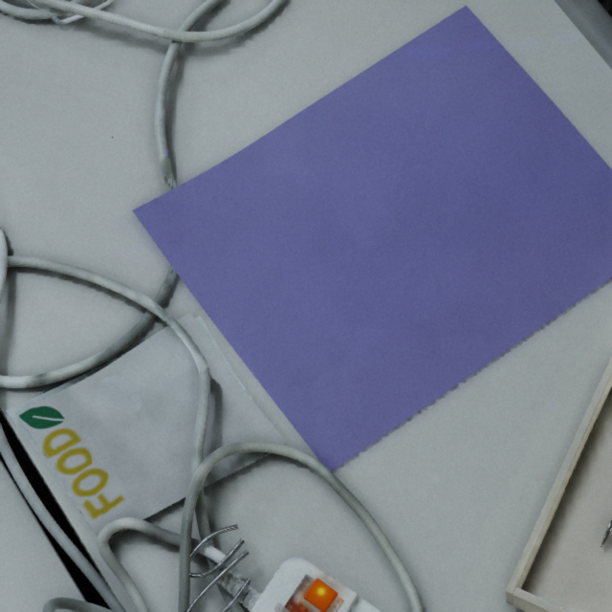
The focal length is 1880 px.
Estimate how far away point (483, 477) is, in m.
1.387
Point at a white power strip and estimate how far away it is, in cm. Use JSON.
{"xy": [302, 576], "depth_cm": 130.7}
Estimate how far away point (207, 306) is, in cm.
144.5
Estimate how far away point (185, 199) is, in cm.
147.8
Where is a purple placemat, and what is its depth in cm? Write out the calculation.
Pixel: (385, 251)
Opposite edges: (228, 343), (562, 112)
Span in the image = √((562 - 228)² + (343 - 112)²) = 406 px
Physical span ≈ 32.9 cm
Depth = focal length · physical span / span in the image = 1880 · 32.9 / 406 = 152.3 cm
